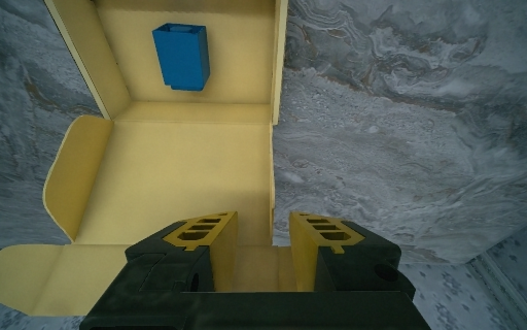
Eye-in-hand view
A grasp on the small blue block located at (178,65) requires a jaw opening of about 4.0 centimeters.
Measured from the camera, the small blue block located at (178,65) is 16.4 centimeters away.
